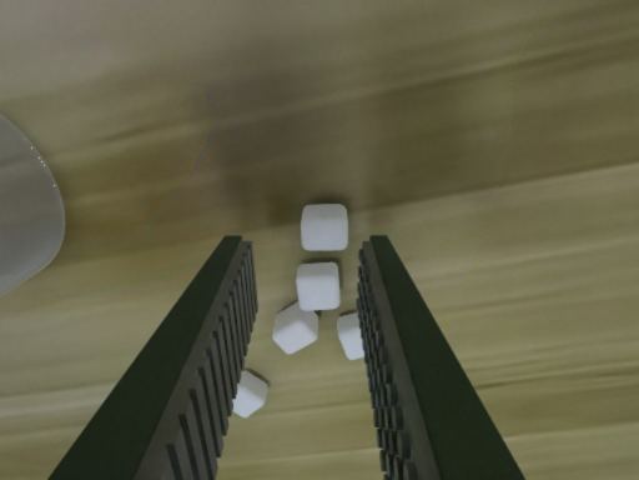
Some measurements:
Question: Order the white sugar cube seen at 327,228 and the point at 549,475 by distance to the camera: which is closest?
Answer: white sugar cube seen at 327,228

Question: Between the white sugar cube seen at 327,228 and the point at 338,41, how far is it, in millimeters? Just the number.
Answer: 58

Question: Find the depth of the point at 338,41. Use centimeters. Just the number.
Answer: 11.2

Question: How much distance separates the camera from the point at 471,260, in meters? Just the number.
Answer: 0.145

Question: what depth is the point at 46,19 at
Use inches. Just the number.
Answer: 4.4

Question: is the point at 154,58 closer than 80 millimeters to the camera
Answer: No.

